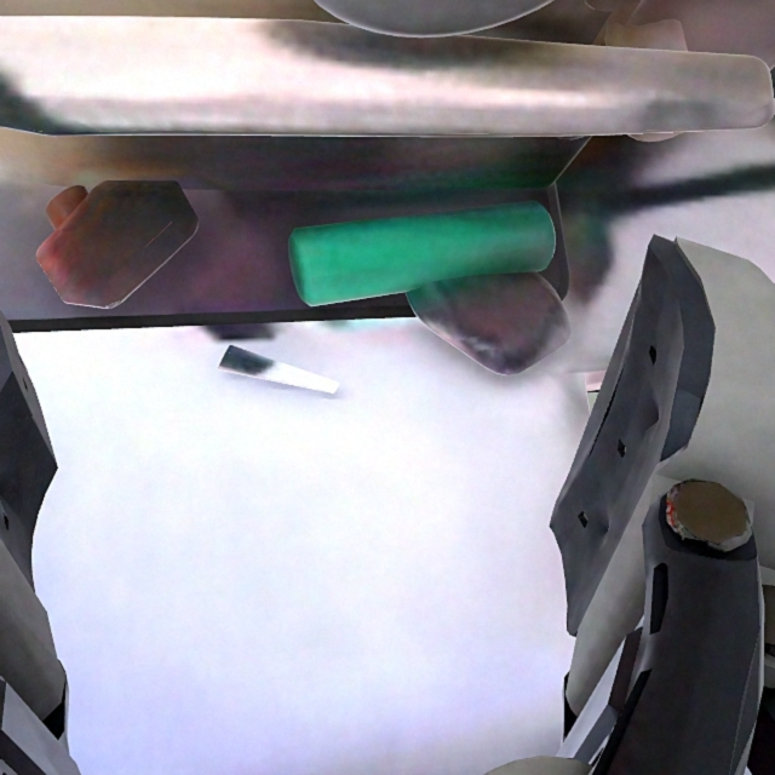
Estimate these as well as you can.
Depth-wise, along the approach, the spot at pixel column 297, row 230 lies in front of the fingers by 4.4 centimetres.
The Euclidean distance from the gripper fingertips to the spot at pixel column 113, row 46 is 4.5 centimetres.
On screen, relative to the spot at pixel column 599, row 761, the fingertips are higher.
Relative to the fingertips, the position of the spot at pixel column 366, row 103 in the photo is higher.
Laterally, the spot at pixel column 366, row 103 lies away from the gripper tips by 0.9 centimetres to the right.
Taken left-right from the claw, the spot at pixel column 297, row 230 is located 0.5 centimetres to the left.
